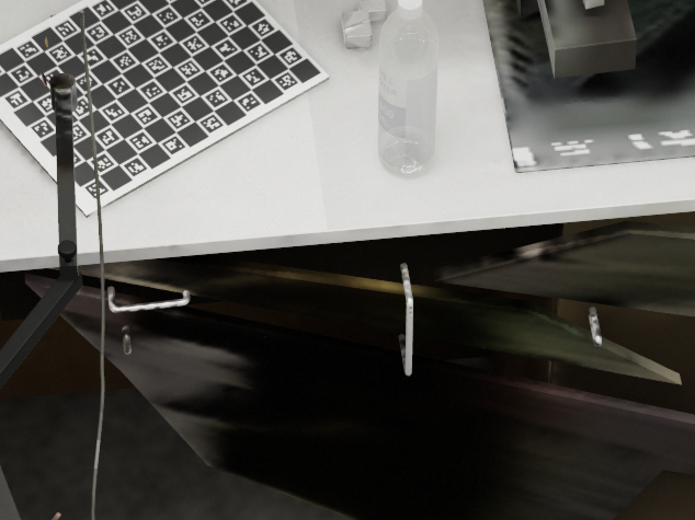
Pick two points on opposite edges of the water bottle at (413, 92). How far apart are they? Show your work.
Real size ≈ 7.2 cm
Edges: (378, 91), (437, 93)
Apparent size = √((437 − 378)² + (93 − 91)²) = 59 px
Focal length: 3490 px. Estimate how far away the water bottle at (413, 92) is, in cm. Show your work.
Depth = focal length × real size ÷ apparent size = 3490 × 7.2 ÷ 59 = 425.9 cm
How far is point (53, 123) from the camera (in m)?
4.469
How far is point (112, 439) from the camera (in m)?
5.238
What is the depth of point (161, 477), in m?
5.189
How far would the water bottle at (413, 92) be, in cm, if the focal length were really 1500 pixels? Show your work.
Depth = focal length × real size ÷ apparent size = 1500 × 7.2 ÷ 59 = 183.1 cm
